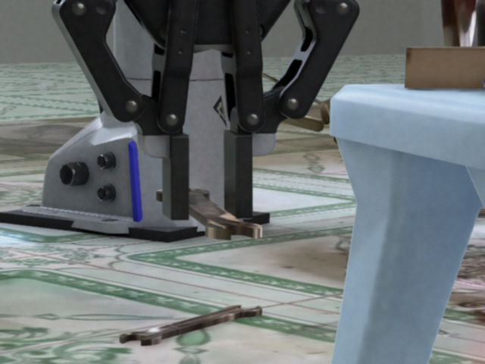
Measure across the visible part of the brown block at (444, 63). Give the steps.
True span ~ 2.3 cm
Opposite edges: (444, 46), (444, 88)
Span in pixels = 88 - 46 = 42 px
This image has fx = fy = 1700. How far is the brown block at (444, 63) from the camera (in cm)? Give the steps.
Depth = focal length * true span / span in pixels = 1700 * 2.3 / 42 = 93.1 cm
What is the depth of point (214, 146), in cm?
159.7
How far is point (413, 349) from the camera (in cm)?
96.1
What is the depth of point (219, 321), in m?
1.177
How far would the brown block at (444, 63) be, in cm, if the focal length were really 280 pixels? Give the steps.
Depth = focal length * true span / span in pixels = 280 * 2.3 / 42 = 15.3 cm
